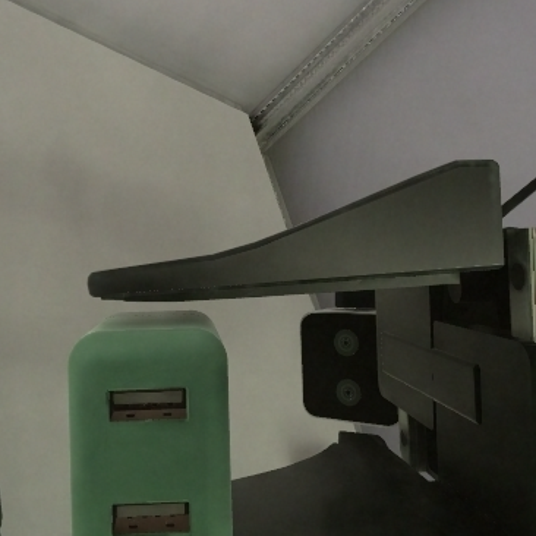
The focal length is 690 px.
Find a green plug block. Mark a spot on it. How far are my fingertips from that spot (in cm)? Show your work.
Where the fingertips would meet: pixel (280, 443), depth ~ 8.5 cm
Green plug block: pixel (132, 374), depth ~ 10.9 cm
Ahead = object depth - fingertip depth = 10.9 - 8.5 = 2.4 cm
Right of the fingertips ~ -2.1 cm
Down from the fingertips ~ -0.4 cm
Distance = sqrt(ahead**2 + right**2 + down**2) = sqrt(2.4**2 + (-2.1)**2 + (-0.4)**2) = 3.2 cm
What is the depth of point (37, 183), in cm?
42.9
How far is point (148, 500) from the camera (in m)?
0.109
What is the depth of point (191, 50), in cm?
64.6
